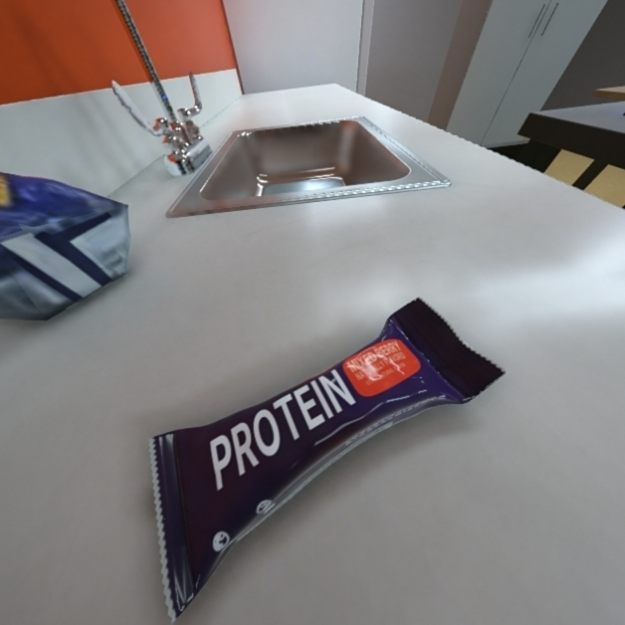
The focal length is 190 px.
Which of the purple snack bar at (198, 505) and the surface at (101, 23) is at the front, depth-wise?
(1) the purple snack bar at (198, 505) (2) the surface at (101, 23)
-> 1
Which of the surface at (255, 340) and the surface at (547, 157) is at the front, depth-wise?
(1) the surface at (547, 157) (2) the surface at (255, 340)
-> 2
Which of the surface at (221, 169) and the surface at (483, 575) is at the front, depth-wise?
(1) the surface at (221, 169) (2) the surface at (483, 575)
-> 2
Which of the surface at (499, 253) and the surface at (148, 183) is at the front, depth-wise?
(1) the surface at (148, 183) (2) the surface at (499, 253)
-> 2
